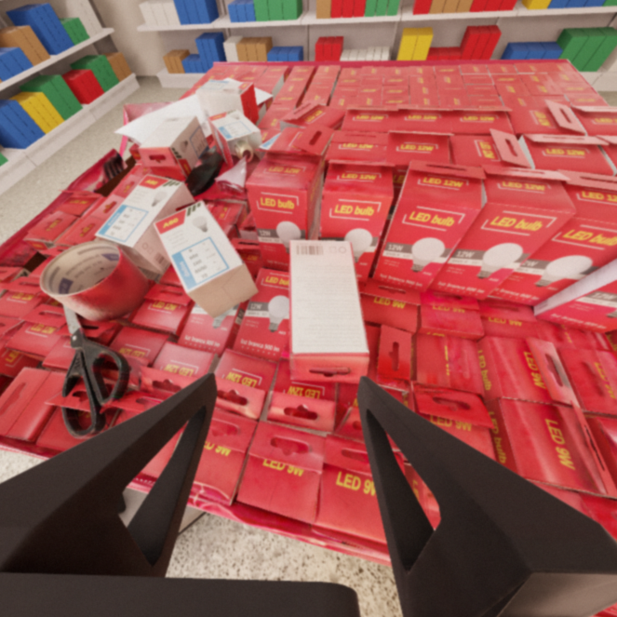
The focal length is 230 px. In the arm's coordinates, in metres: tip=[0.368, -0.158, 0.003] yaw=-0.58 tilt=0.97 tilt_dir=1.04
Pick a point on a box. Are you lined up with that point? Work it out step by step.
Box: pixel (335, 340)
Where the gripper would land if lowered straight down: (297, 409)
Error right in the image ~ 0.030 m
Error up in the image ~ 0.041 m
Image right, in the arm's axes = (cos(yaw), sin(yaw)) = (cos(-0.58), sin(-0.58)) = (0.836, -0.548)
Image up, in the arm's axes = (-sin(yaw), cos(yaw)) = (0.548, 0.836)
Move = error right * image right + error up * image up = 0.030 * (0.836, -0.548) + 0.041 * (0.548, 0.836) = (0.048, 0.018) m
Goal = tip + move = (0.368, -0.158) + (0.048, 0.018) = (0.416, -0.140) m
Distance to move = sqrt(0.048**2 + 0.018**2) = 0.051 m
Lined up (within 0.02 m)? 0.051 >= 0.02, so no
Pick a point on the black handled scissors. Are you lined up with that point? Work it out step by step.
Black handled scissors: pixel (87, 361)
Where the gripper would land if lowered straight down: (297, 409)
Error right in the image ~ -0.199 m
Error up in the image ~ 0.037 m
Image right, in the arm's axes = (cos(yaw), sin(yaw)) = (cos(-0.58), sin(-0.58)) = (0.836, -0.548)
Image up, in the arm's axes = (-sin(yaw), cos(yaw)) = (0.548, 0.836)
Move = error right * image right + error up * image up = -0.199 * (0.836, -0.548) + 0.037 * (0.548, 0.836) = (-0.146, 0.140) m
Goal = tip + move = (0.368, -0.158) + (-0.146, 0.140) = (0.222, -0.018) m
Distance to move = sqrt((-0.146)**2 + 0.140**2) = 0.202 m
Lined up (within 0.02 m)? 0.202 >= 0.02, so no
